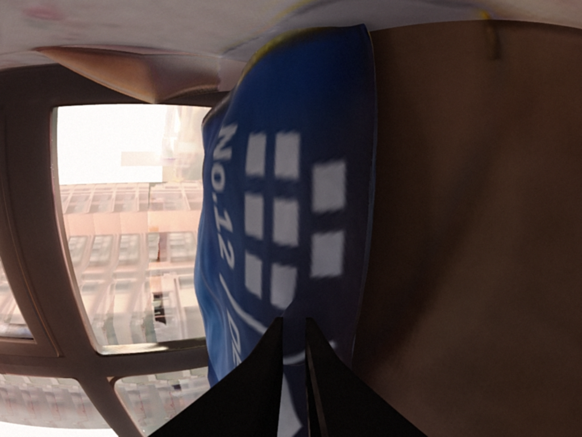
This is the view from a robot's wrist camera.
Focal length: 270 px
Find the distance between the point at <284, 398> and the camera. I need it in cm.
12.6 cm.

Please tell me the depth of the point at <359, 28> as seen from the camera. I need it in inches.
4.2 in.

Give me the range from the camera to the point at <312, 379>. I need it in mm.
66 mm.

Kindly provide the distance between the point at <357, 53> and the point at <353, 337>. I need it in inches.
5.8 in.

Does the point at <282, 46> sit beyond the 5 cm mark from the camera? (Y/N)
Y.

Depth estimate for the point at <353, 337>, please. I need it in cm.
13.4 cm.

